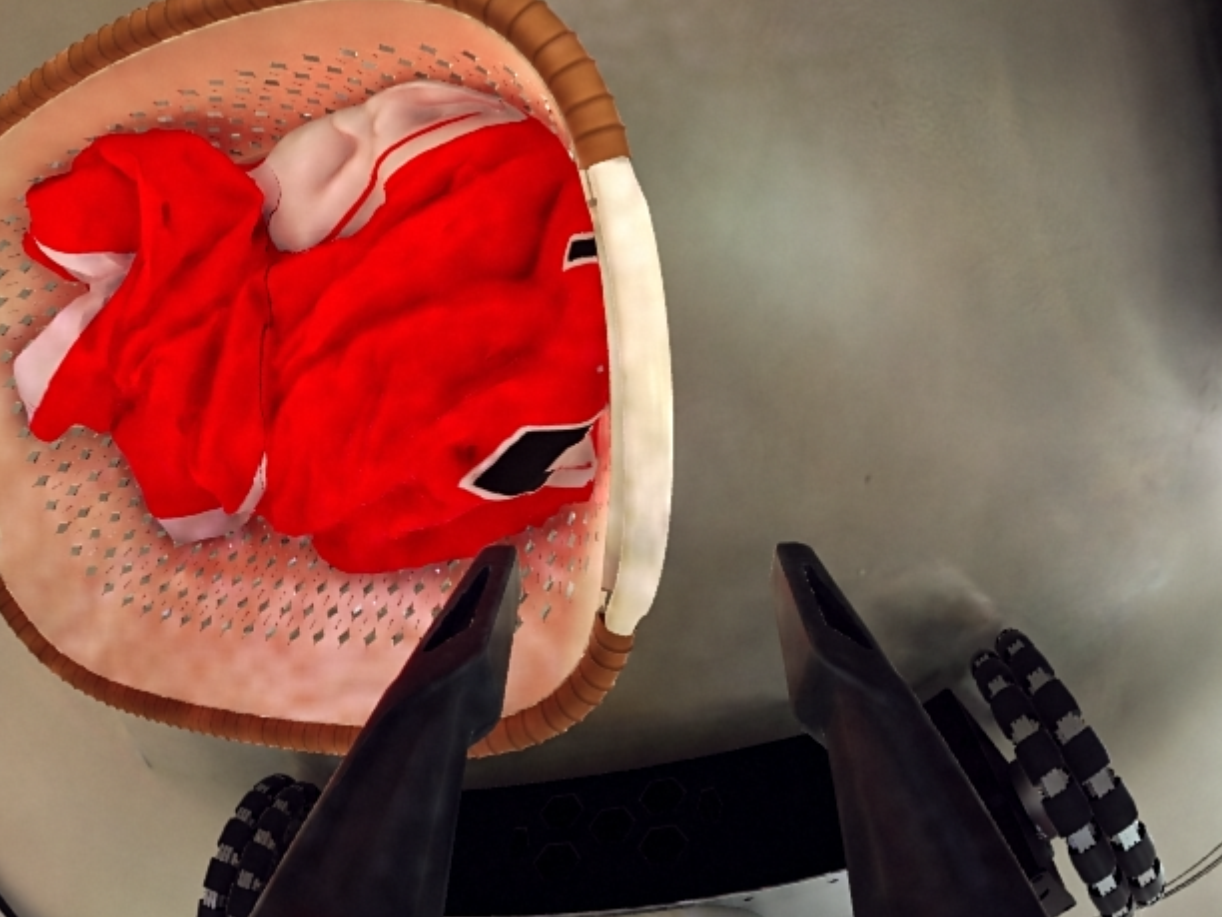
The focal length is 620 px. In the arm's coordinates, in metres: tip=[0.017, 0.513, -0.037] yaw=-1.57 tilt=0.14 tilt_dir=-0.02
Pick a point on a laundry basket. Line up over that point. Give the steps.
Laundry basket: pixel (192, 66)
Where the gripper would land: (647, 468)
Error right in the picture ≈ -0.128 m
Error up in the picture ≈ 0.108 m
Picture right, in the arm's axes = (cos(yaw), sin(yaw)) = (cos(-1.57), sin(-1.57)) = (0.001, -1.000)
Picture up, in the arm's axes = (-sin(yaw), cos(yaw)) = (1.000, 0.001)
Move = error right × picture right + error up × picture up = -0.128 × (0.001, -1.000) + 0.108 × (1.000, 0.001) = (0.108, 0.128) m
Target = tip + move = (0.017, 0.513) + (0.108, 0.128) = (0.125, 0.641) m
Distance to move = √(0.108² + 0.128²) = 0.167 m
Lined up to begin with (within 0.02 m)? 0.167 ≥ 0.02, so no
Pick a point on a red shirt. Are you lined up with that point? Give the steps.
Red shirt: pixel (414, 390)
Where the gripper would land: (647, 468)
Error right in the picture ≈ -0.080 m
Error up in the picture ≈ -0.011 m, ignoring height (the point only appears above the landing spot because of the viewpoint)
Picture right, in the arm's axes = (cos(yaw), sin(yaw)) = (cos(-1.57), sin(-1.57)) = (0.001, -1.000)
Picture up, in the arm's axes = (-sin(yaw), cos(yaw)) = (1.000, 0.001)
Move = error right × picture right + error up × picture up = -0.080 × (0.001, -1.000) + (-0.011) × (1.000, 0.001) = (-0.011, 0.080) m
Target = tip + move = (0.017, 0.513) + (-0.011, 0.080) = (0.006, 0.593) m
Distance to move = √((-0.011)² + 0.080²) = 0.081 m
Lined up (within 0.02 m)? 0.081 ≥ 0.02, so no
